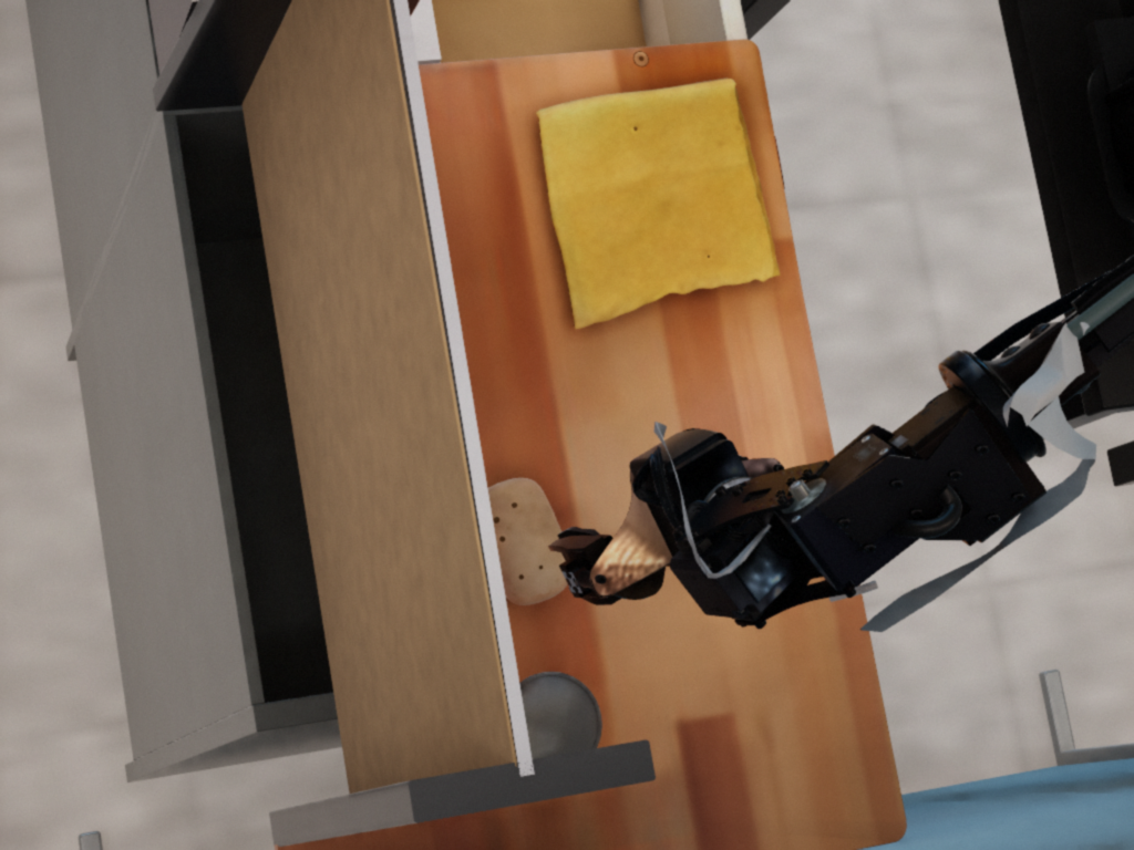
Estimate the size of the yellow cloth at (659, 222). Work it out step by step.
Real size ≈ 10.2 cm
Edge pixels: (631, 92), (675, 293)
Size in the image = √((675 − 631)² + (293 − 92)²) = 206 px
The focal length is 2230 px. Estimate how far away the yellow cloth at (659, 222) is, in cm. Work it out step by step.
Distance = focal length × real size / size in the image = 2230 × 10.2 / 206 = 110.4 cm
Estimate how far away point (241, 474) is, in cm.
125.8
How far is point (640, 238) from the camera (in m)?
1.079
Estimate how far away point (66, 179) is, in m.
1.413
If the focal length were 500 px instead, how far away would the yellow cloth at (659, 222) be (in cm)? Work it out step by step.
Distance = focal length × real size / size in the image = 500 × 10.2 / 206 = 24.8 cm
